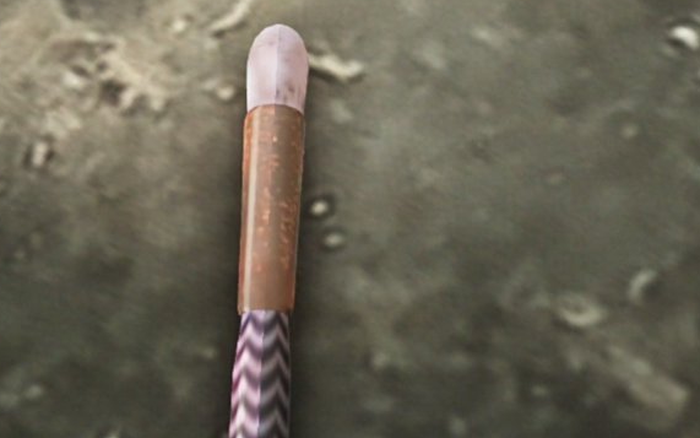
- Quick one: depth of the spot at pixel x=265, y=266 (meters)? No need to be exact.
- about 0.13 m
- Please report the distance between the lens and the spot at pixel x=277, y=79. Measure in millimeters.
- about 142 mm
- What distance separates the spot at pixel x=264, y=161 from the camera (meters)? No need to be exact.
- about 0.14 m
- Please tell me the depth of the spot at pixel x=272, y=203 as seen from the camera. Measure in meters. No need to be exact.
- about 0.14 m
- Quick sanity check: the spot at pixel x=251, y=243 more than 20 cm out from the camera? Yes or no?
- no
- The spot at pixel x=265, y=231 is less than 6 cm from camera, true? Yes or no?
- no
